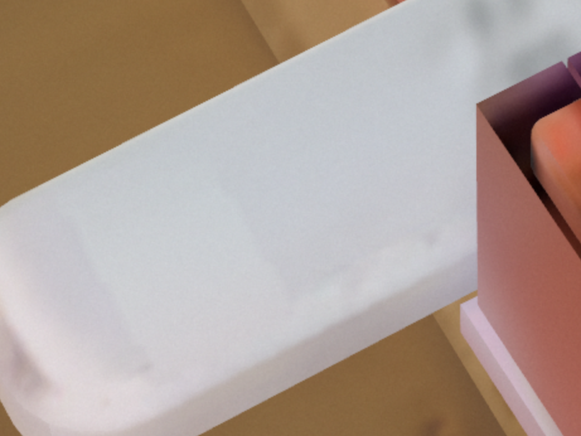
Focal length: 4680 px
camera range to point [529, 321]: 51.1 centimetres
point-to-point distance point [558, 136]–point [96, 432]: 7.3 centimetres
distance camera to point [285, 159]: 53.1 centimetres
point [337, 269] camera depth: 52.4 centimetres
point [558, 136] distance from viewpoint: 47.6 centimetres
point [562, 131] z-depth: 47.6 centimetres
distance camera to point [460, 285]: 53.5 centimetres
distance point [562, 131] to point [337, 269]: 5.5 centimetres
